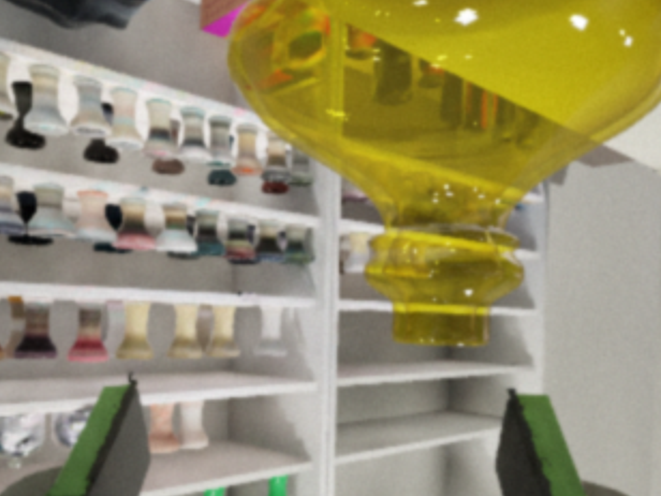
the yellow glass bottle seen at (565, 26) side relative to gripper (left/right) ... Right.
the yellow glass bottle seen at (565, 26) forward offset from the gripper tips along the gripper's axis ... 38 millimeters.
